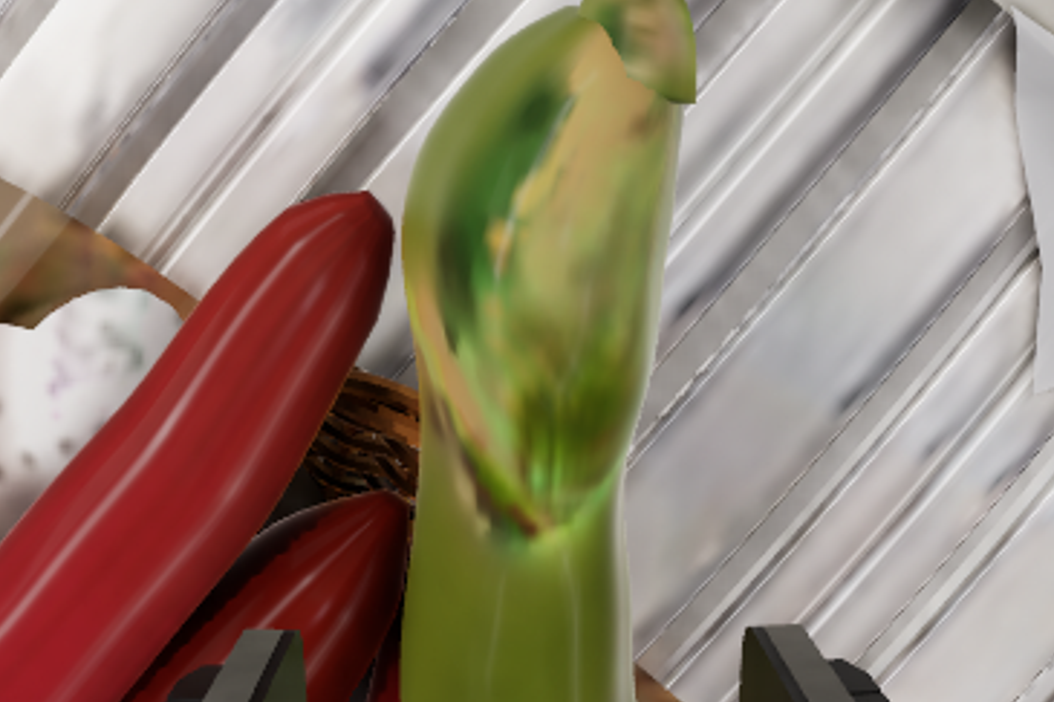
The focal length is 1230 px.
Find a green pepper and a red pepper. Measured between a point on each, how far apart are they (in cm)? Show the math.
Green pepper: at (489, 654), depth ≈ 18.6 cm
Red pepper: at (238, 440), depth ≈ 19.7 cm
Gap in the image plane ≈ 5.2 cm
Depth gap = 19.7 - 18.6 = 1.1 cm
Straight-line distance = √(gap in the image plane² + depth gap²) = √(5.2² + 1.1²) = 5.3 cm
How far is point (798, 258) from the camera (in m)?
0.265
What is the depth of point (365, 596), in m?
0.217
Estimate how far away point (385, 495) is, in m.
0.221
